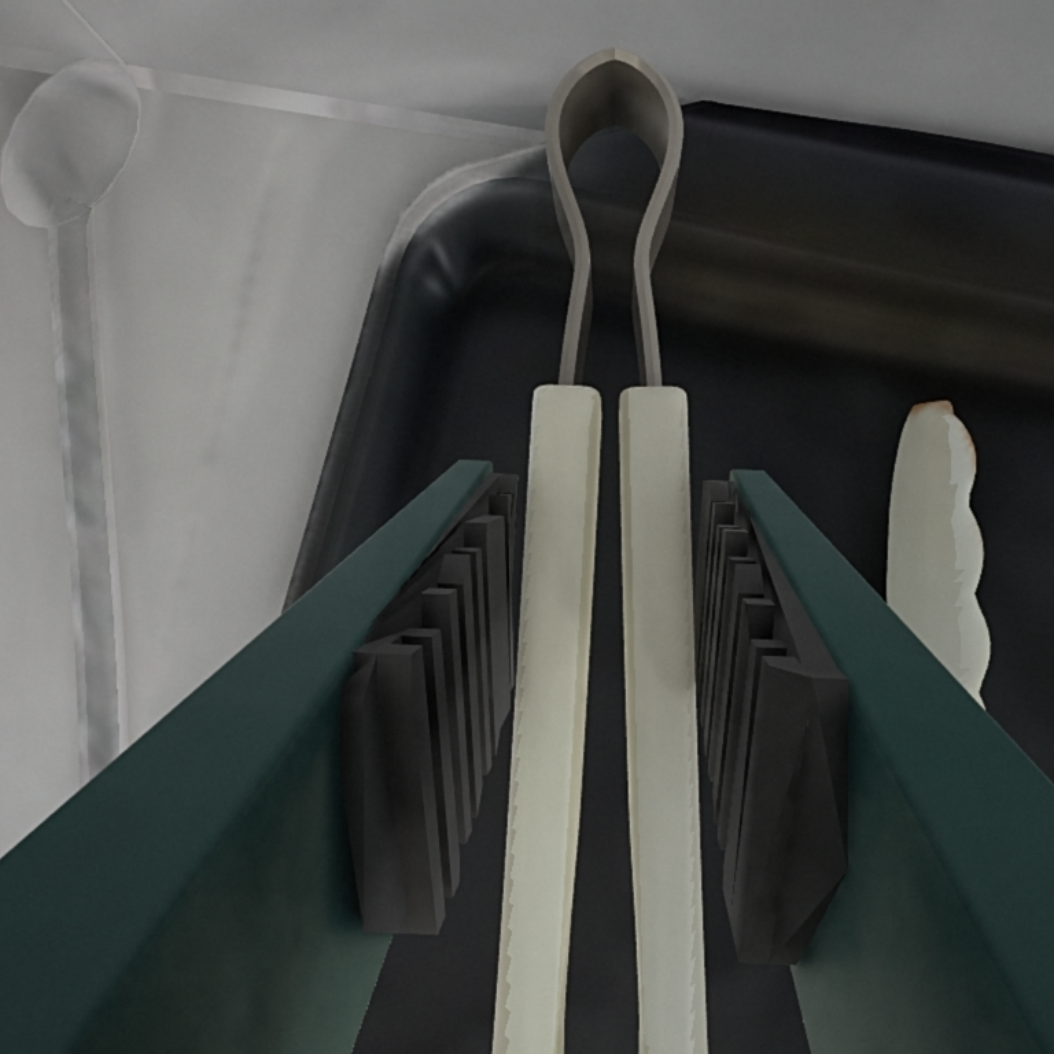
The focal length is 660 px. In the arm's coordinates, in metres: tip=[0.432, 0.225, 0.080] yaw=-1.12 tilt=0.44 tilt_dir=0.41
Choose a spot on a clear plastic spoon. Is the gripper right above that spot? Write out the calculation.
Clear plastic spoon: pixel (83, 166)
Spot straight below the gripper: (606, 571)
Gap right in the picture ≈ -0.142 m
Gap up in the picture ≈ 0.102 m
Picture right, in the arm's axes = (cos(yaw), sin(yaw)) = (cos(-1.12), sin(-1.12)) = (0.436, -0.900)
Picture up, in the arm's axes = (-sin(yaw), cos(yaw)) = (0.900, 0.436)
Move = gap right · picture right + gap up · picture up = -0.142 · (0.436, -0.900) + 0.102 · (0.900, 0.436) = (0.030, 0.172) m
Target = tip + move = (0.432, 0.225) + (0.030, 0.172) = (0.462, 0.397) m
Distance to move = √(0.030² + 0.172²) = 0.175 m
Lined up (within 0.02 m)? 0.175 ≥ 0.02, so no
